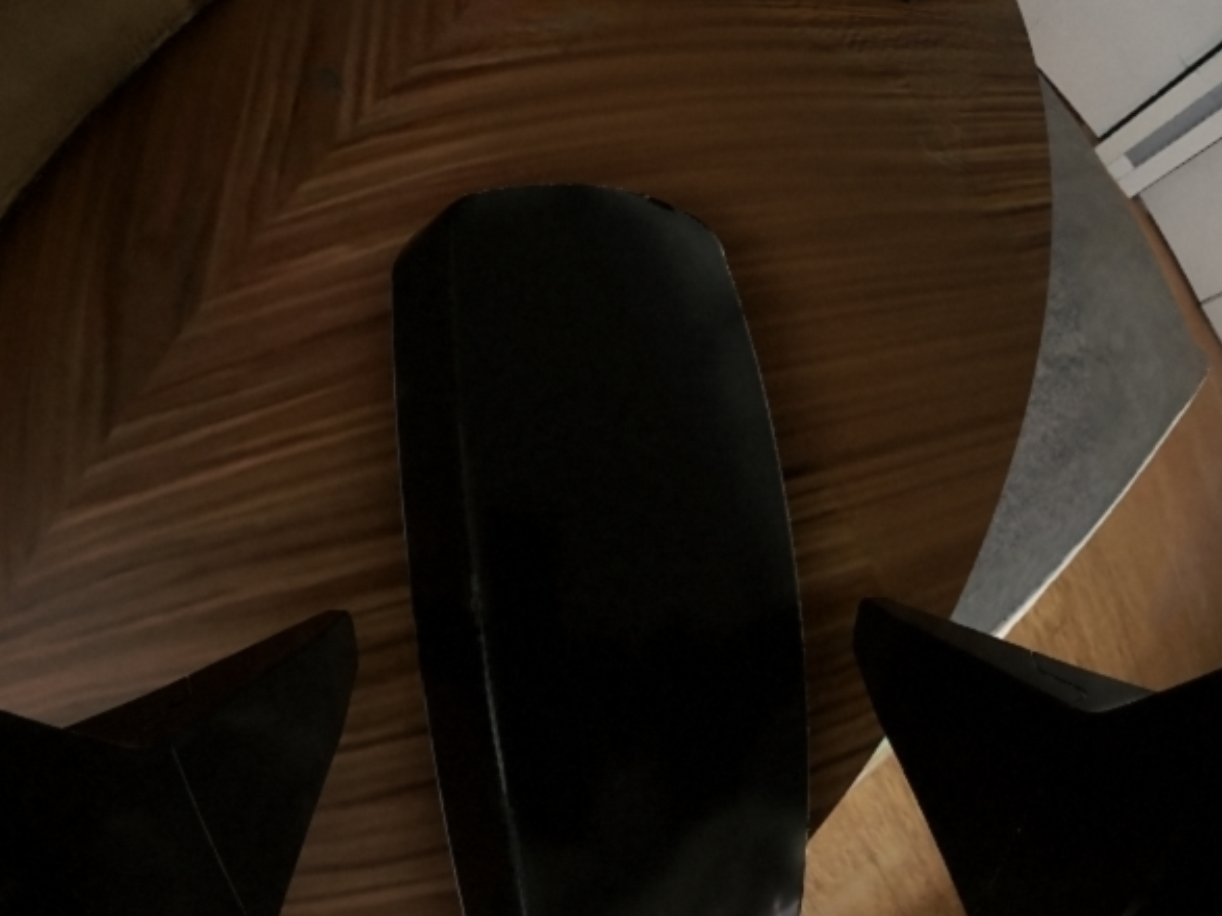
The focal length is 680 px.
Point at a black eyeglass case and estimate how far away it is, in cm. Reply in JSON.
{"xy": [621, 771], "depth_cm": 9.8}
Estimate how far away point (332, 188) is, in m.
0.13
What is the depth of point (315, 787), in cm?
9.0
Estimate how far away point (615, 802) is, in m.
0.10
